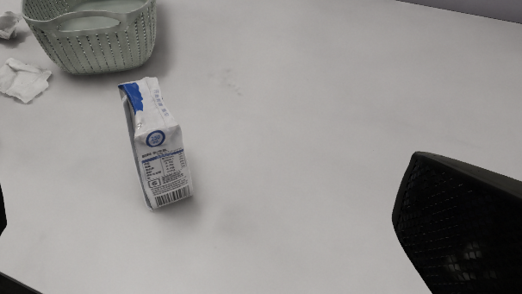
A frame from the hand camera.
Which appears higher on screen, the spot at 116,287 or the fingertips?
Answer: In the photo, the fingertips appear higher than the spot at 116,287.
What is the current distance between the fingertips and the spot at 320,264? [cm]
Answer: 25.6 centimetres in a straight line.
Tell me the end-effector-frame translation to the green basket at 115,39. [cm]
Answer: 11.7 centimetres left, 0.5 centimetres up and 33.9 centimetres forward, gripper frame.
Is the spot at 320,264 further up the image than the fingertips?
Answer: No.
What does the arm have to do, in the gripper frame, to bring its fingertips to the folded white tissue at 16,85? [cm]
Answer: In the end effector's own frame, reaching the folded white tissue at 16,85 takes a move of 24.7 centimetres left, 5.2 centimetres down and 34.7 centimetres forward.
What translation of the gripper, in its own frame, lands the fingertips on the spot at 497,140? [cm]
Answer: Measured from the fingertips in the end effector's frame, the spot at 497,140 lies 31.1 centimetres right, 9.9 centimetres down and 28.2 centimetres forward.
